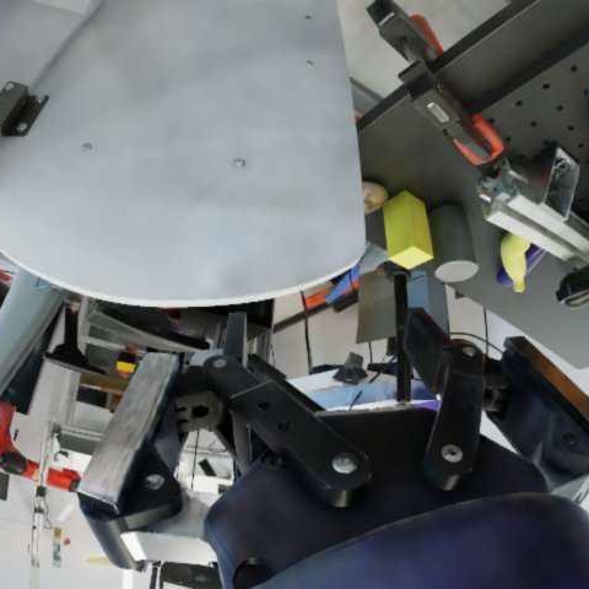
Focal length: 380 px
The yellow block at [411, 253] or the grey cylinder at [460, 260] — which is the hand nearer to? Answer: the yellow block
In the approach direction, what's the distance between the fingertips and the yellow banana at [515, 260]? Don't use digits. Answer: eighteen centimetres
Is the yellow banana at [515, 260] right of the gripper or left of it? Answer: right
Camera-to-surface at [302, 243] range? Don't use digits. Answer: twenty centimetres
